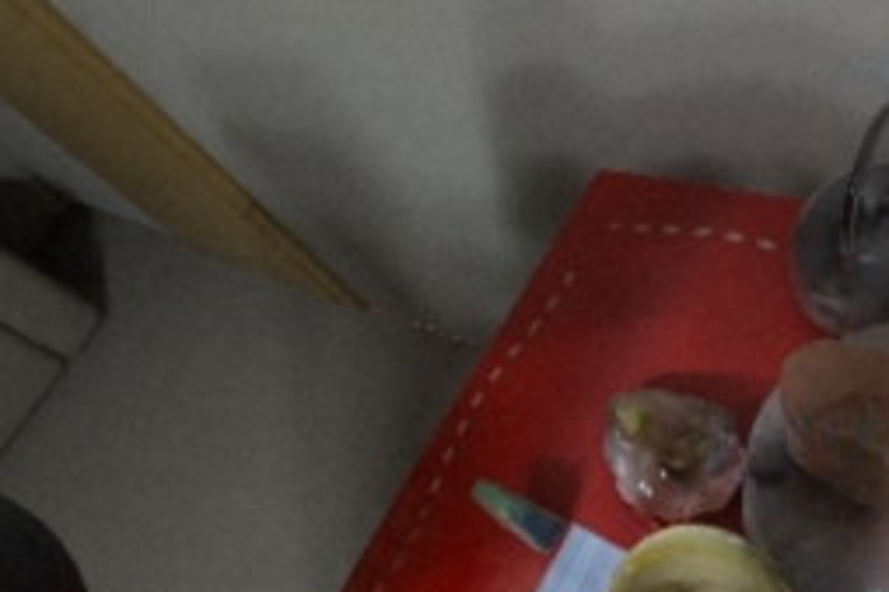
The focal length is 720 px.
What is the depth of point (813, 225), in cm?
50.5
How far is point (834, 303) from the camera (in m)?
0.509
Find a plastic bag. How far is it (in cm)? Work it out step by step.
Location: (680, 436)
Opposite edges: (613, 470), (738, 440)
Size in the image = √((738 - 613)² + (470 - 440)²) = 129 px
True size ≈ 9.7 cm
Depth = focal length × true size / size in the image = 720 × 9.7 / 129 = 54.1 cm
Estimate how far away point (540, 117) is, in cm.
74.1
